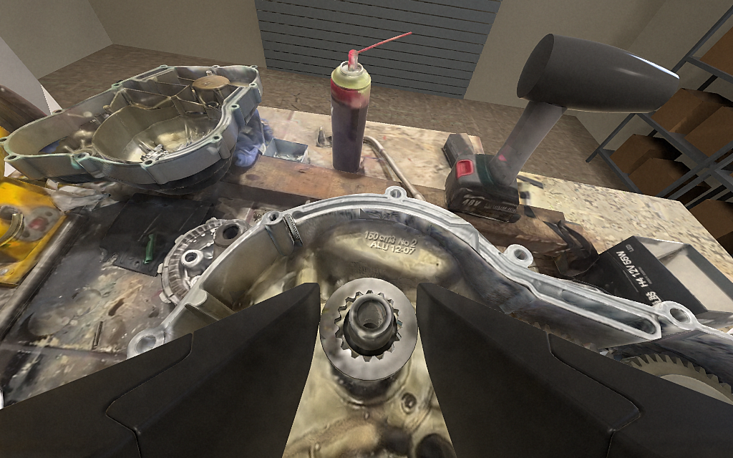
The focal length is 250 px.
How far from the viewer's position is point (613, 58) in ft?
0.737

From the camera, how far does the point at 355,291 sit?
76mm

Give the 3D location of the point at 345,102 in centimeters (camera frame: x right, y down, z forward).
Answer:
(-2.7, -16.1, 31.7)

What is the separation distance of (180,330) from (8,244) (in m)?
0.368

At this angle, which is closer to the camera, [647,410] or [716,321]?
[647,410]

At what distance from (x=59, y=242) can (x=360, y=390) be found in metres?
0.426

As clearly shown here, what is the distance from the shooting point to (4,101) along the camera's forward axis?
0.264 metres

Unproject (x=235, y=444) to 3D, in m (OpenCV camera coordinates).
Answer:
(-0.017, 0.027, 0.032)

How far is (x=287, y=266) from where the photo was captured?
150 millimetres

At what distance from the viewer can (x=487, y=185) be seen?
328 millimetres

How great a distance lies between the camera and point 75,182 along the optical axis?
0.914ft

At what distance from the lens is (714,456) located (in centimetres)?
1.7

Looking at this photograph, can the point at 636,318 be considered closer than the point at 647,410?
No

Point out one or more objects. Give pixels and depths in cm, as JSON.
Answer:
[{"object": "small splined ring", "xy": [396, 362], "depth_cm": 6.5}, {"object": "small grey tray", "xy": [290, 146], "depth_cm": 42.3}, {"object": "gear", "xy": [649, 364], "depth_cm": 11.0}, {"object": "silver engine side cover", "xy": [71, 150], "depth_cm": 30.2}, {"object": "dark grey flat plate", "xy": [149, 222], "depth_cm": 33.5}]

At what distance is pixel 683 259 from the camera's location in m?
0.349

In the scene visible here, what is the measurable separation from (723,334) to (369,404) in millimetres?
144

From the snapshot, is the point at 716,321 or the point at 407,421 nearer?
the point at 407,421

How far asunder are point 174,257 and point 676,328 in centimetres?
39.6
